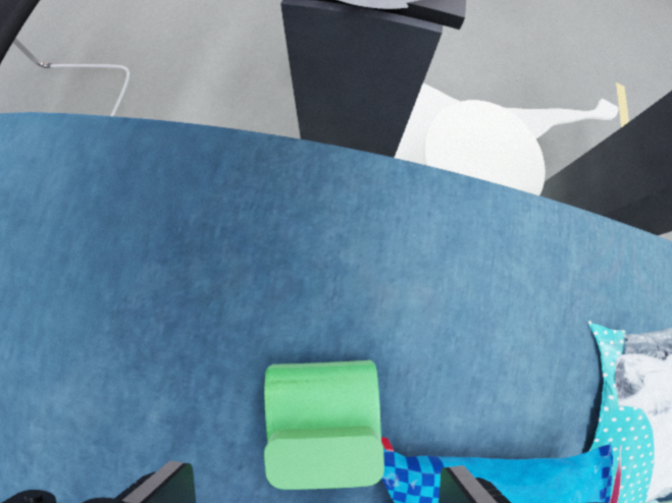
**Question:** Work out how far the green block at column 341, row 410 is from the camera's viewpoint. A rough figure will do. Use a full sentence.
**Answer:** The green block at column 341, row 410 appears at a camera distance of 0.20 m.

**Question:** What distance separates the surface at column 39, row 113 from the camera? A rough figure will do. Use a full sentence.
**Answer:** Seen from the camera, the surface at column 39, row 113 lies at a depth of 0.27 m.

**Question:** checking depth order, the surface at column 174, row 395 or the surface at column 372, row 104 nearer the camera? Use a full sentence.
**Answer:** Between the surface at column 174, row 395 and the surface at column 372, row 104, the one more in the foreground is the surface at column 174, row 395.

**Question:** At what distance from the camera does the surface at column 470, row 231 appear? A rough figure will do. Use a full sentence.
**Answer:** In this image, the depth of the surface at column 470, row 231 is roughly 0.25 m.

